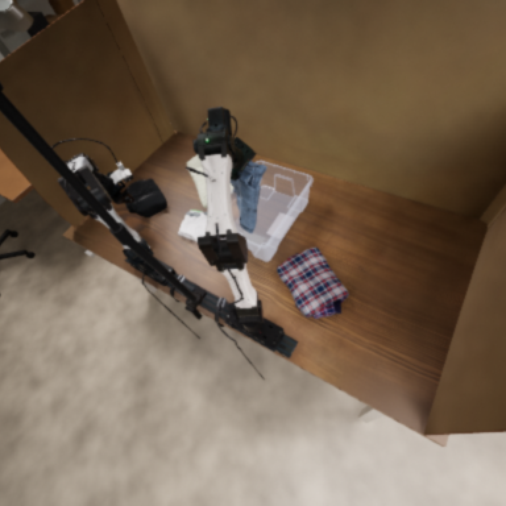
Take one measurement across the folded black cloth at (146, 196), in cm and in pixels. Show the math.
Real span ~ 17.5 cm
Endpoints: (126, 207), (160, 190)
Span in pixels = sqrt((160 - 126)**2 + (207 - 190)**2) = 38 px
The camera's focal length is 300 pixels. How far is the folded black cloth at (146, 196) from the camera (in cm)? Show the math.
Distance = focal length * real span / span in pixels = 300 * 17.5 / 38 = 138.2 cm
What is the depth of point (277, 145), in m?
1.396
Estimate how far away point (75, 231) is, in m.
1.452
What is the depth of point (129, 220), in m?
1.429
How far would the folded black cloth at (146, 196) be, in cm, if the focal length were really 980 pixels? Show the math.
Distance = focal length * real span / span in pixels = 980 * 17.5 / 38 = 451.3 cm
